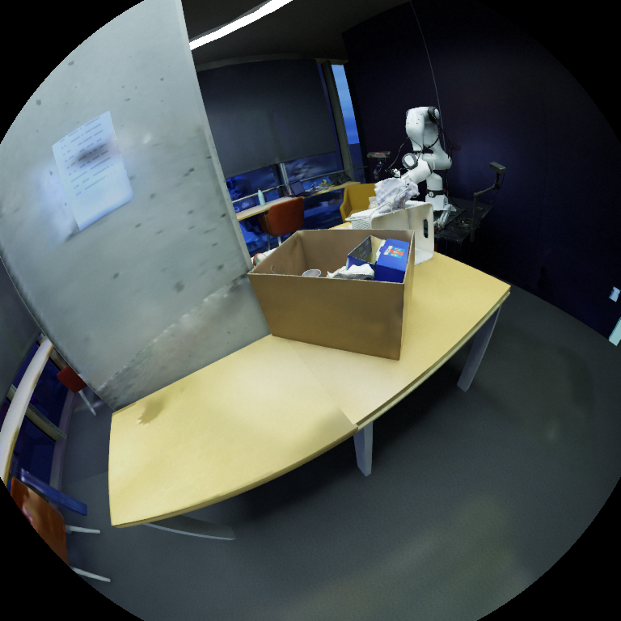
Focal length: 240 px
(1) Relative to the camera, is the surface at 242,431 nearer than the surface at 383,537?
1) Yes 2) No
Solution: 1)
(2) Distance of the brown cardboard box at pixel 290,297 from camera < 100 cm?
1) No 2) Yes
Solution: 2)
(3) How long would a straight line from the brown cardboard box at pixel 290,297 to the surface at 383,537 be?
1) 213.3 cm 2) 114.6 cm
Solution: 2)
